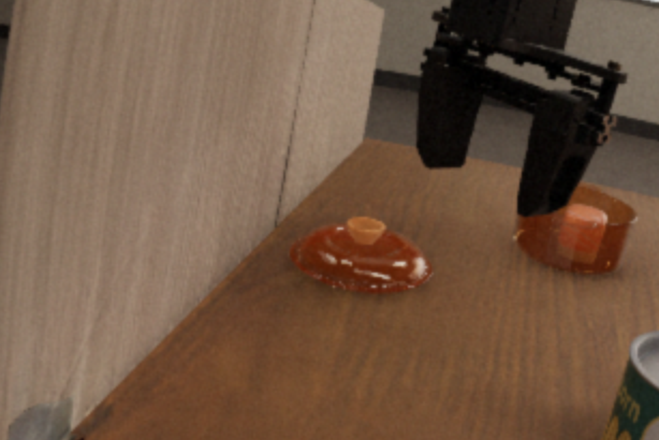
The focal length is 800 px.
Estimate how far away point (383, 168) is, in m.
0.681
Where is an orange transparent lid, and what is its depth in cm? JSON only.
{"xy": [368, 258], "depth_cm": 45.6}
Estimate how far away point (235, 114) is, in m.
0.414
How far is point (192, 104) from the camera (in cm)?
35.8
